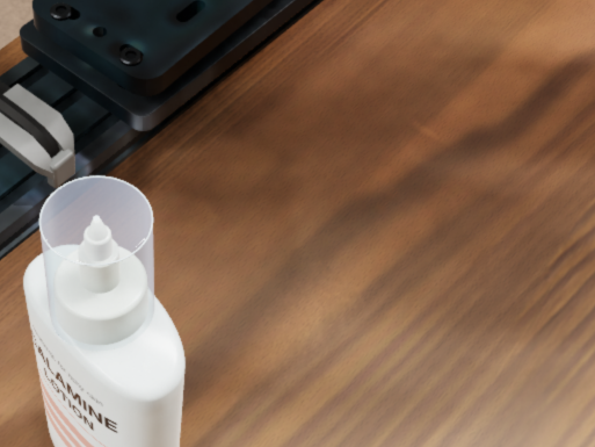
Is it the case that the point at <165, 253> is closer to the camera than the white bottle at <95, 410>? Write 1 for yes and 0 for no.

0

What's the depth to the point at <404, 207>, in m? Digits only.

0.515

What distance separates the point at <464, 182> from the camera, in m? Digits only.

0.526

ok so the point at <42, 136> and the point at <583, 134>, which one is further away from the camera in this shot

point at <583, 134>

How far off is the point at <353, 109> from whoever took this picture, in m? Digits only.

0.546

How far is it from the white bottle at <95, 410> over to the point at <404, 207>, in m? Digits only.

0.195

